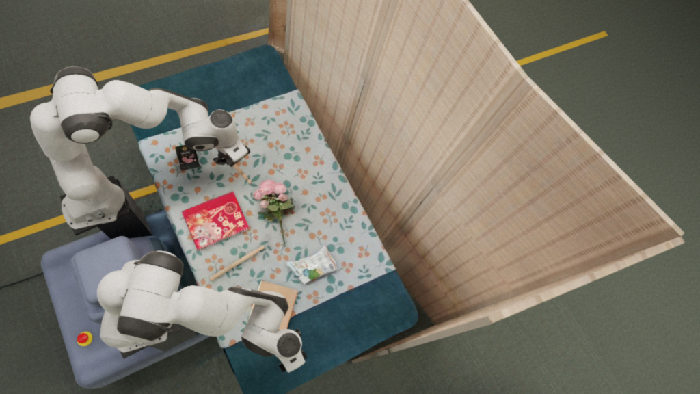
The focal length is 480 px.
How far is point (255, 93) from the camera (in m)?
2.144
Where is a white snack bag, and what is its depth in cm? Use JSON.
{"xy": [313, 264], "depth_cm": 186.9}
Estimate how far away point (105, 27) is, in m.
3.010
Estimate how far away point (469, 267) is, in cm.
192.7
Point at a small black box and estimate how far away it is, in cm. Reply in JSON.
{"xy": [190, 156], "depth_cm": 193.7}
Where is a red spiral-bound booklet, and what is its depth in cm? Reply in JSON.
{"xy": [218, 215], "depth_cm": 190.7}
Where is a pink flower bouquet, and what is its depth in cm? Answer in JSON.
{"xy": [268, 187], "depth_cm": 190.8}
